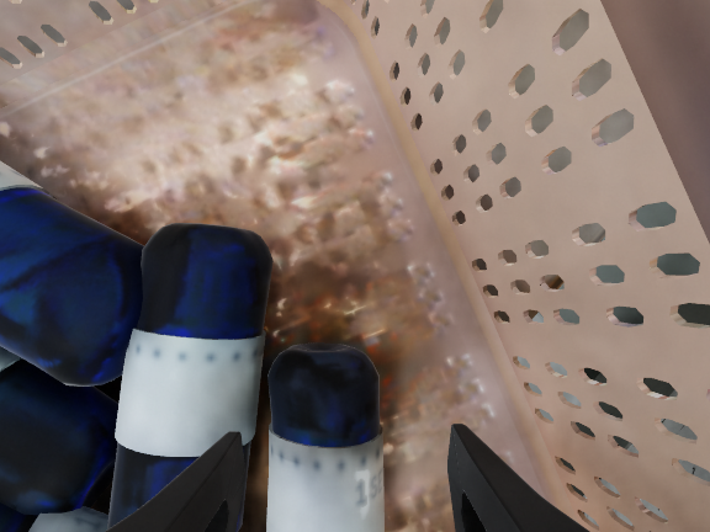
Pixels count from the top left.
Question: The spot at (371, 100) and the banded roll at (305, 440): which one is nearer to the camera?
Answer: the banded roll at (305, 440)

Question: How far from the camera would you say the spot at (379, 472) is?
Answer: 13.4 cm

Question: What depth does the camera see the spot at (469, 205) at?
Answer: 13.6 cm

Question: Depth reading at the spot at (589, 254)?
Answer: 9.6 cm

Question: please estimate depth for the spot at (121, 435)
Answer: 13.0 cm

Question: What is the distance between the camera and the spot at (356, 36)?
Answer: 16.2 cm

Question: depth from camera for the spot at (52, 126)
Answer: 17.2 cm

